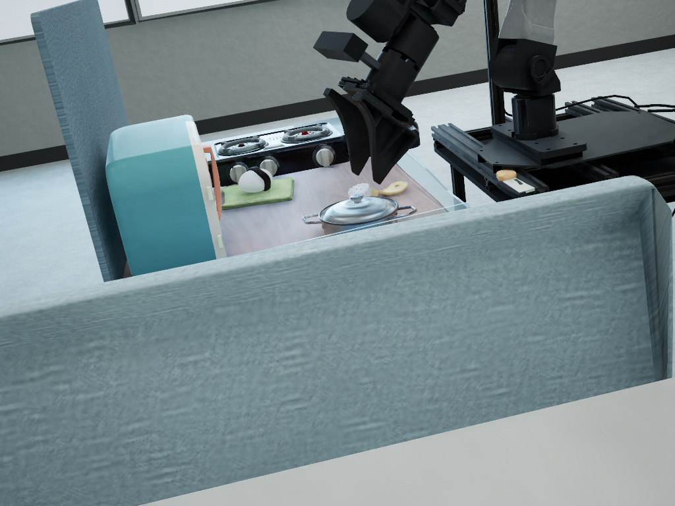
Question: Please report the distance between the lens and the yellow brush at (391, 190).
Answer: 1085 millimetres.

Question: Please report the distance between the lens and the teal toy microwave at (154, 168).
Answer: 848 millimetres.

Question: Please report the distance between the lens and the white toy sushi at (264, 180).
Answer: 1148 millimetres.

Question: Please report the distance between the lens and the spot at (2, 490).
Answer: 678 millimetres.

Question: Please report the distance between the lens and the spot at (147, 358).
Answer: 664 millimetres.

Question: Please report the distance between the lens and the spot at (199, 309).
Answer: 657 millimetres.

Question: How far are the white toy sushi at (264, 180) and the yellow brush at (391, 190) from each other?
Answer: 195 millimetres.

